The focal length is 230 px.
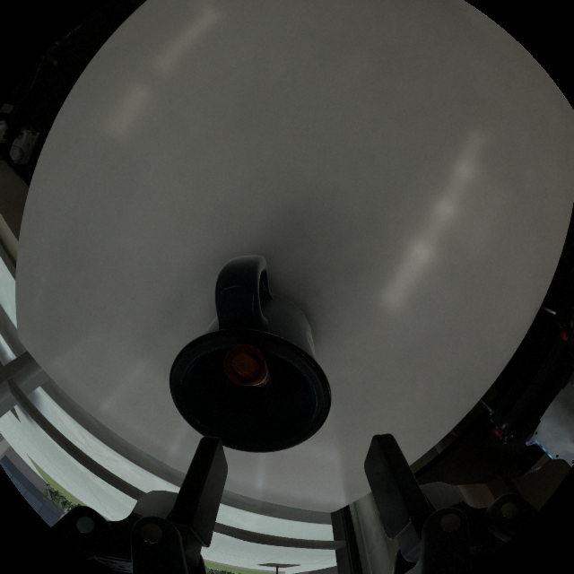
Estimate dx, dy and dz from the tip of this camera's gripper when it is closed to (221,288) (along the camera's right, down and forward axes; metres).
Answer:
(-0.040, -0.061, 0.052)

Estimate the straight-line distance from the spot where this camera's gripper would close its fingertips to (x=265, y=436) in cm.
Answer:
9.0

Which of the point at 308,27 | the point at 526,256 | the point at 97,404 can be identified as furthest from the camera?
the point at 97,404

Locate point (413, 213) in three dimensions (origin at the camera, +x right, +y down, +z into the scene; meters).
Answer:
(0.118, -0.069, 0.189)

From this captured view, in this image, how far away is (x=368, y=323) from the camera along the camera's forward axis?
0.215m

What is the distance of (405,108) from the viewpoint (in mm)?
161

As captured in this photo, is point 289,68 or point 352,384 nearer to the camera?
point 289,68

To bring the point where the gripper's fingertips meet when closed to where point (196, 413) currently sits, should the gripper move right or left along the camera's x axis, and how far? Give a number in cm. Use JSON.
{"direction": "left", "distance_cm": 6.6}

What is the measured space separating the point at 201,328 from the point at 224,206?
0.389 ft

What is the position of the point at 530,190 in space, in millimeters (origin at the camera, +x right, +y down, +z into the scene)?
(336, -133, 172)

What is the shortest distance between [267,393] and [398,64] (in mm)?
368

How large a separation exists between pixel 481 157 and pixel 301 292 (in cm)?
26.1

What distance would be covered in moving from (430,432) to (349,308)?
0.270 meters

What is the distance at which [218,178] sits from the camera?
0.183 m

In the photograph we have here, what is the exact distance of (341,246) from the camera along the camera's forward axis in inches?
7.77

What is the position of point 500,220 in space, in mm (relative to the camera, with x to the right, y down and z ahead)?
(253, -79, 186)

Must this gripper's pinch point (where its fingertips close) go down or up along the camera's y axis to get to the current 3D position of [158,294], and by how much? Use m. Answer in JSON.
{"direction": "up", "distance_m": 0.054}

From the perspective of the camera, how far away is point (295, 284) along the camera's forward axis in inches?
8.11

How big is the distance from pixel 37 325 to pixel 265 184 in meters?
0.434

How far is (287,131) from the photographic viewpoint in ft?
0.565

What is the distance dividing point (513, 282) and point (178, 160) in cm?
41.7

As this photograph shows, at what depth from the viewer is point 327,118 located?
16.9 centimetres

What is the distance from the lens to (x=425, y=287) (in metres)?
0.206

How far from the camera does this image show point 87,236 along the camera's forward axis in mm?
193

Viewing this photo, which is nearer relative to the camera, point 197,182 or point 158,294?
point 197,182

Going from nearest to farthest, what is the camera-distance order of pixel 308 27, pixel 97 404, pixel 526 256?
pixel 308 27 → pixel 526 256 → pixel 97 404
